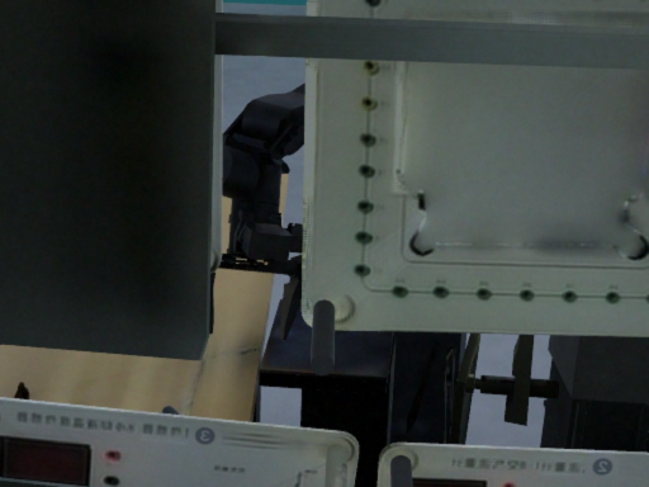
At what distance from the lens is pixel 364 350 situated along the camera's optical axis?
1.86 meters

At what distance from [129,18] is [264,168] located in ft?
2.53

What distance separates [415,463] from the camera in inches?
48.36

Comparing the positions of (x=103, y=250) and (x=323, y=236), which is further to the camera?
(x=323, y=236)

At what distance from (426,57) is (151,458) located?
0.43 meters

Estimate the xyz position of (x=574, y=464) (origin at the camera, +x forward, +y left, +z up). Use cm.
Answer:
(122.5, -21.1, -18.6)

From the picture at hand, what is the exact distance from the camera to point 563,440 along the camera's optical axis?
73.13 inches

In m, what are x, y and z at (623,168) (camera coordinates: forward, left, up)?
(1.120, -0.230, 0.058)

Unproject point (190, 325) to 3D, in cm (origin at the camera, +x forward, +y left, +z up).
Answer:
(102.2, 9.4, -5.7)

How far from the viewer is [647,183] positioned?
1125mm

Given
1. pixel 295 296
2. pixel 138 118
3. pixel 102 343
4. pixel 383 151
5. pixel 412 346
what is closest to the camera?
pixel 138 118

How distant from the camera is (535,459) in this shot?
4.016ft

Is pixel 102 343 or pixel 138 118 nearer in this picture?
pixel 138 118

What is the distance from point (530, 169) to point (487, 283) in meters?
0.10

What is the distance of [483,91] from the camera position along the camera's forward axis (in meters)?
1.10

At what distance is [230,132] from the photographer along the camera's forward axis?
171.4 cm

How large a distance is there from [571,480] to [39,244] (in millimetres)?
503

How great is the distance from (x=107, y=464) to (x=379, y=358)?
0.66 metres

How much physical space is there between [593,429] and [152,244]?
0.97 meters

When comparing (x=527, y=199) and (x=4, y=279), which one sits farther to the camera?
(x=527, y=199)

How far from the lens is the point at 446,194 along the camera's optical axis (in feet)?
3.70

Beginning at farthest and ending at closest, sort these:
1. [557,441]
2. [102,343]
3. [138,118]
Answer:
[557,441] → [102,343] → [138,118]

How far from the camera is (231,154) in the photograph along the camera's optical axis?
1633 millimetres
